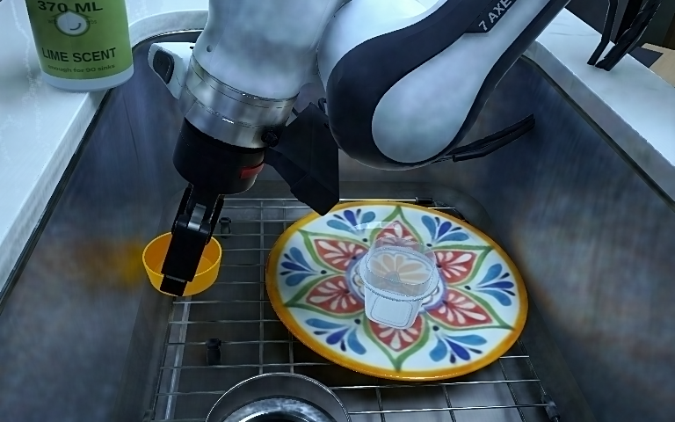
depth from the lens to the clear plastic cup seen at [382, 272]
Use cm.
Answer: About 57.5 cm.
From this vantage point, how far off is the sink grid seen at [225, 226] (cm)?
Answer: I'd say 67.8 cm.
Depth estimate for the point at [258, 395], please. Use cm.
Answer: Estimated at 52.2 cm.
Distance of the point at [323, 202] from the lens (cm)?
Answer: Depth: 46.5 cm.
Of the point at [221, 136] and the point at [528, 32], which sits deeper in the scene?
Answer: The point at [221, 136] lies farther out.
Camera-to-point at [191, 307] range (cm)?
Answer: Looks like 59.2 cm.
